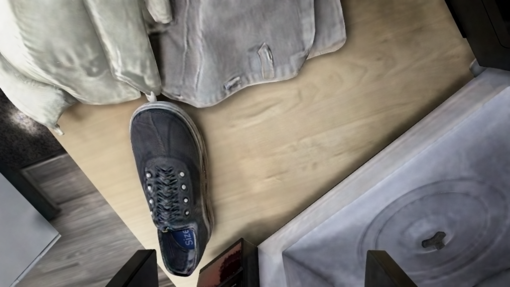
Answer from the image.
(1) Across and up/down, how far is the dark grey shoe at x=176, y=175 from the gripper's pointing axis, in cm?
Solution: Left 9.2 cm, down 1.1 cm
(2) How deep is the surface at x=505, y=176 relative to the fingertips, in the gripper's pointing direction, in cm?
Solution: 17.5 cm
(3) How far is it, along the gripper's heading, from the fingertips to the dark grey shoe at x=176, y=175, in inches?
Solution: 6.2 in
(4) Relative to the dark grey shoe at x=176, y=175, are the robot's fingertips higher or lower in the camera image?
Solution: Lower
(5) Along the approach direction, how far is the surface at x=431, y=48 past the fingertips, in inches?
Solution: 7.1 in
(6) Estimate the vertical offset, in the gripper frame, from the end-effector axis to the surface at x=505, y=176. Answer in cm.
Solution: Down 1.7 cm
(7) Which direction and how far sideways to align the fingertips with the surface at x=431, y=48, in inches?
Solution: Right 7.8 in
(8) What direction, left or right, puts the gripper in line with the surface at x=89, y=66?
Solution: Left
